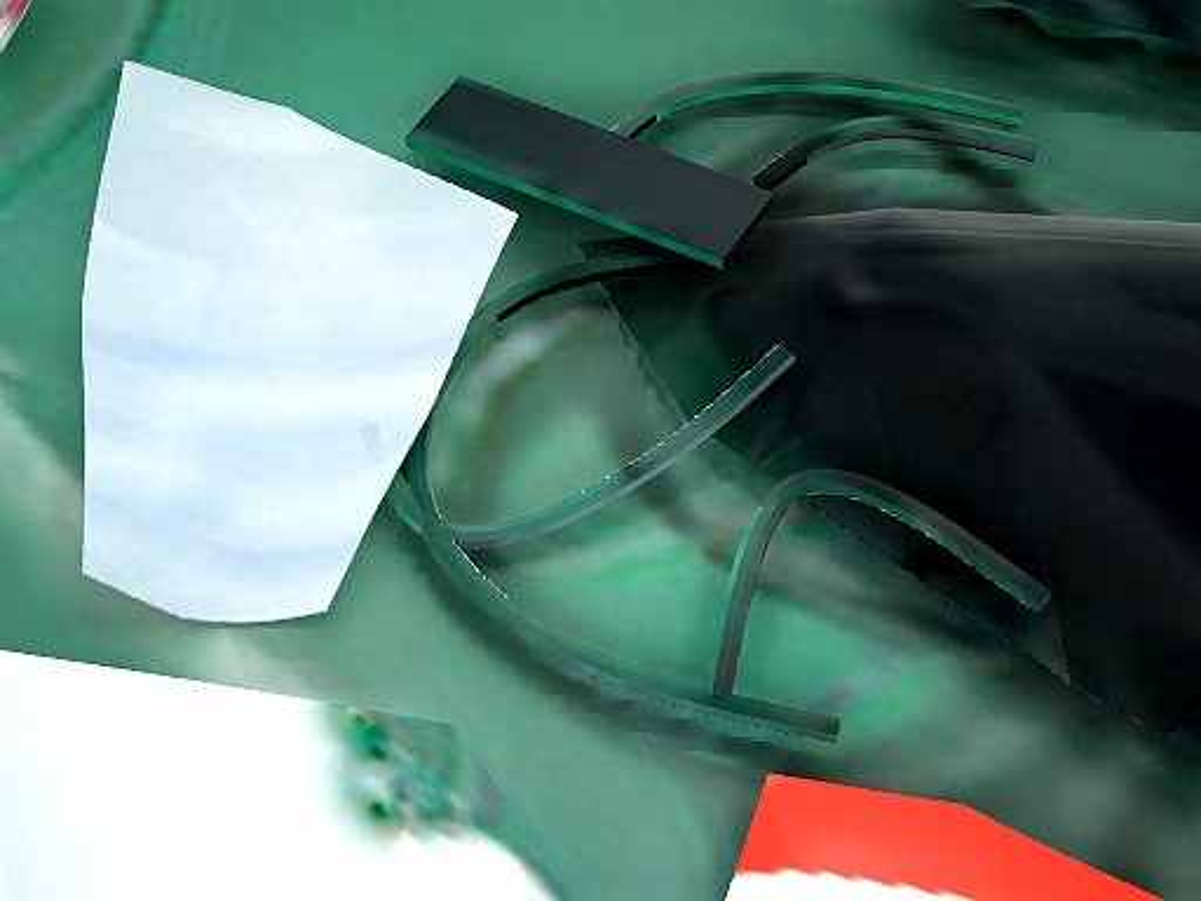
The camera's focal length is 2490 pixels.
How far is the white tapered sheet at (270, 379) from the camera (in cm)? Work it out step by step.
Real size ≈ 7.4 cm
Opposite edges: (82, 295), (412, 443)
Apparent size = sqrt((412 - 82)^2 + (443 - 295)^2) = 362 px
Depth = focal length * real size / apparent size = 2490 * 7.4 / 362 = 50.9 cm
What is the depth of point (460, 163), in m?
0.536
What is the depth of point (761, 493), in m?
0.511
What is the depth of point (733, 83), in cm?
55.5
